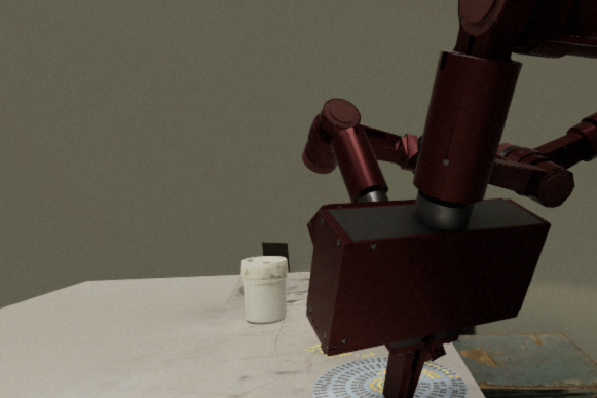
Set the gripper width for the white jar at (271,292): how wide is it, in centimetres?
approx. 5.9 centimeters

